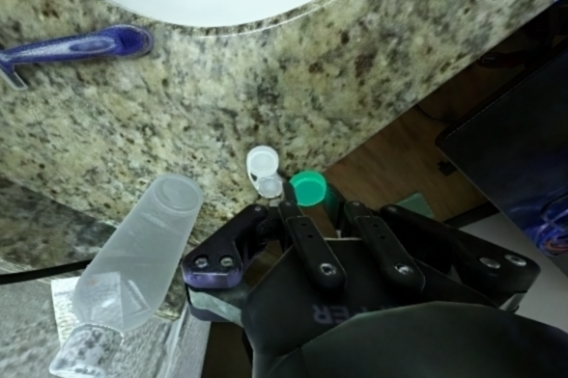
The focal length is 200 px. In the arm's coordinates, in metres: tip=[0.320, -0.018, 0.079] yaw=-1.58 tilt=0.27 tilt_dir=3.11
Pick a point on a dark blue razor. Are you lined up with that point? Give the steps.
Dark blue razor: pixel (128, 36)
Where the gripper would land: (298, 160)
Gap right in the image ≈ -0.129 m
Gap up in the image ≈ 0.105 m
Image right, in the arm's axes = (cos(yaw), sin(yaw)) = (cos(-1.58), sin(-1.58)) = (-0.009, -1.000)
Image up, in the arm's axes = (-sin(yaw), cos(yaw)) = (1.000, -0.009)
Move = gap right × image right + gap up × image up = -0.129 × (-0.009, -1.000) + 0.105 × (1.000, -0.009) = (0.106, 0.128) m
New position = tip + move = (0.320, -0.018) + (0.106, 0.128) = (0.426, 0.110) m
Length of the move = √(0.106² + 0.128²) = 0.166 m
Lined up (within 0.02 m)? 0.166 ≥ 0.02, so no
